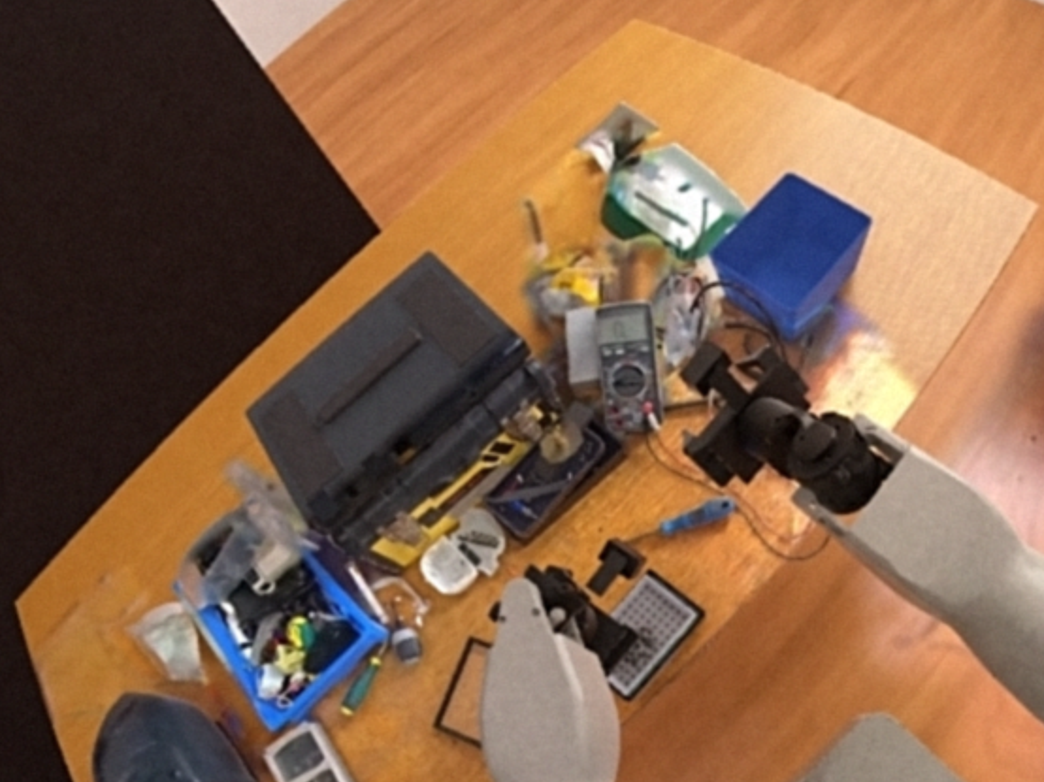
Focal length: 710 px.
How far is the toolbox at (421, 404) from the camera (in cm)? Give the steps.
Physical size: about 35.0 cm
Edges: (299, 511), (510, 327)
Size in pixels = sqrt((510 - 299)^2 + (511 - 327)^2) = 280 px
Distance = focal length * physical size / size in pixels = 710 * 35.0 / 280 = 88.8 cm
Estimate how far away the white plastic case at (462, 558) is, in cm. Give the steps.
Physical size: about 12.6 cm
Edges: (435, 586), (497, 524)
Size in pixels = sqrt((497 - 435)^2 + (586 - 524)^2) = 88 px
Distance = focal length * physical size / size in pixels = 710 * 12.6 / 88 = 101.7 cm
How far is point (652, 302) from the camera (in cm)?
107.7
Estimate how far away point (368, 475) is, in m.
0.84
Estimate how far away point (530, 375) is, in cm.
89.0
